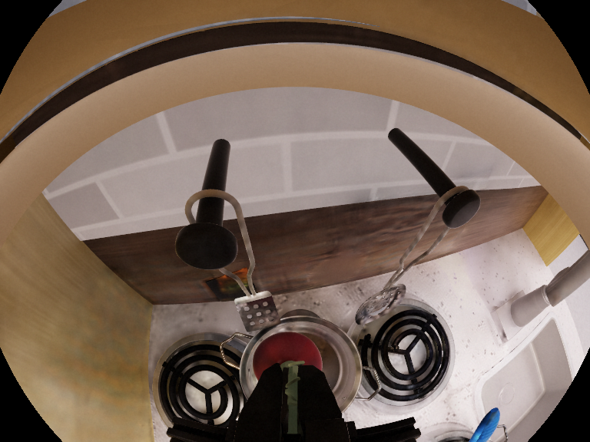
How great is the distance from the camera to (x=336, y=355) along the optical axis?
179 mm

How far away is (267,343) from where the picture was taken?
0.132 m

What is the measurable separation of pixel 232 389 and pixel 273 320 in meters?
0.088

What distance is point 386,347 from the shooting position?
0.179 m

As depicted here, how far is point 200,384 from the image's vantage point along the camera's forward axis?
0.164m

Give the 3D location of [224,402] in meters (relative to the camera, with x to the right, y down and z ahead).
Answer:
(-0.064, 0.165, 0.146)

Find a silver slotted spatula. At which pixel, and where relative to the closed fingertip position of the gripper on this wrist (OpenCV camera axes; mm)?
(262,298), offset (-21, -28, 45)

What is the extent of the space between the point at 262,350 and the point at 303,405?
71 mm

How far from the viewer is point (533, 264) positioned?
235 millimetres

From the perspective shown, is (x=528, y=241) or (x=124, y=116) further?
(x=528, y=241)

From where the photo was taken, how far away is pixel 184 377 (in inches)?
6.18

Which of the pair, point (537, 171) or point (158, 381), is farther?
point (158, 381)

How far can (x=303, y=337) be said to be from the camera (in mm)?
137

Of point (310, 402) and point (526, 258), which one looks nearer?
point (310, 402)

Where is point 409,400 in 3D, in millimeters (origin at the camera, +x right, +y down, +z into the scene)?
(109, 171, 140)

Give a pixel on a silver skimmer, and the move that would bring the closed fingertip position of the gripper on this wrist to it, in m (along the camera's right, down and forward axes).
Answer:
(366, 315), offset (0.059, -0.003, 0.065)

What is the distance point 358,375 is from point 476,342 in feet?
0.584

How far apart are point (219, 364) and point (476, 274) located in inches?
13.95

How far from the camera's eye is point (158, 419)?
0.132 m
